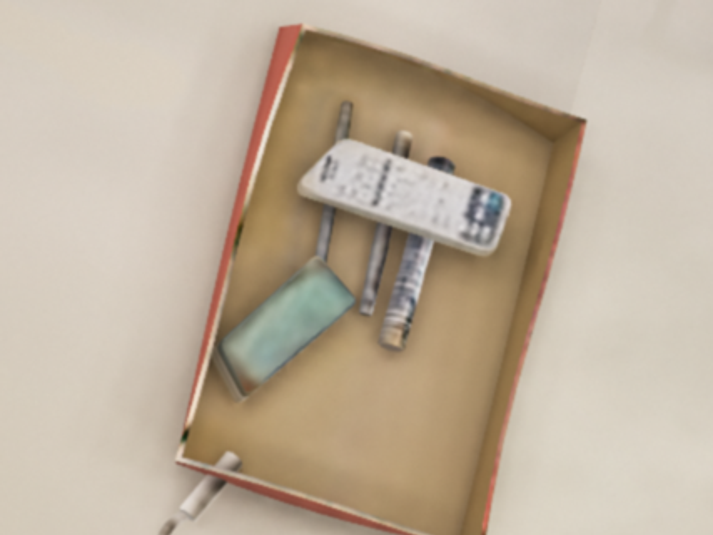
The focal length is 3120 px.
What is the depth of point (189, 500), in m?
2.17
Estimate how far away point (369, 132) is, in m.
2.29
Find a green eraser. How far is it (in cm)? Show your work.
Pixel: (254, 361)
Endpoints: (222, 380), (337, 277)
Span in the image = sqrt((337 - 222)^2 + (380 - 277)^2) = 154 px
Real span ≈ 10.9 cm
Depth = focal length * real span / span in the image = 3120 * 10.9 / 154 = 220.8 cm
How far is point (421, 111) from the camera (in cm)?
230.9
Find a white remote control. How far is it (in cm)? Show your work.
Pixel: (416, 201)
Endpoints: (315, 163), (504, 228)
Span in the image = sqrt((504 - 315)^2 + (228 - 163)^2) = 200 px
Real span ≈ 14.3 cm
Depth = focal length * real span / span in the image = 3120 * 14.3 / 200 = 223.1 cm
